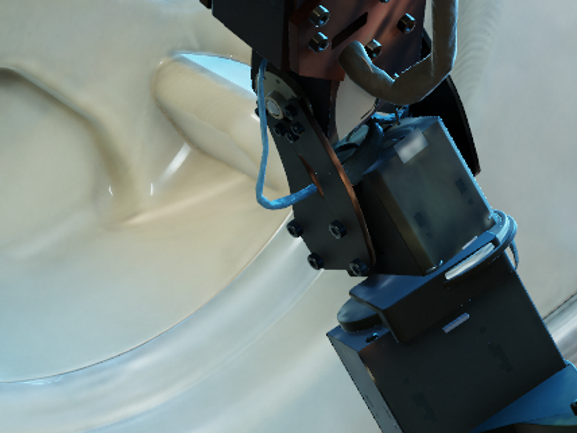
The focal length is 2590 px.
Relative to the camera, pixel (157, 368) sits at a depth of 82.7 centimeters.
The estimated depth of pixel (410, 348) from the camera is 71.2 centimeters.
The vector from pixel (201, 240) to pixel (55, 134) has a length of 6.8 centimeters.
The nearer to the camera, of pixel (522, 362) and pixel (201, 240), is pixel (522, 362).
Looking through the camera, pixel (240, 6) is about 65.5 centimeters away.
The distance of pixel (157, 368) from pixel (205, 428) is about 2.7 centimeters.
The distance from the camera to pixel (205, 428) is 81.4 centimeters.
Between pixel (410, 348) and pixel (240, 6), the distance is 11.5 centimeters.
